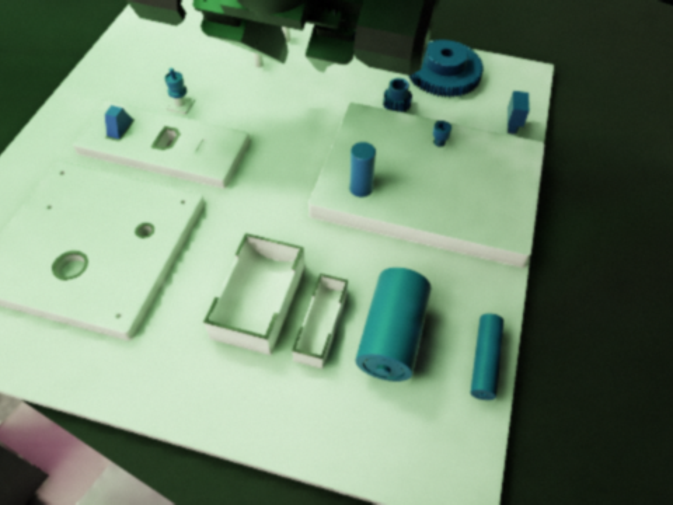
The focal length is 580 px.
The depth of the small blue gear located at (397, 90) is 17.6 inches.
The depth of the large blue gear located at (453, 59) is 18.4 inches.
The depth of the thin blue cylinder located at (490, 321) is 13.4 inches.
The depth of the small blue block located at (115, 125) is 16.7 inches.
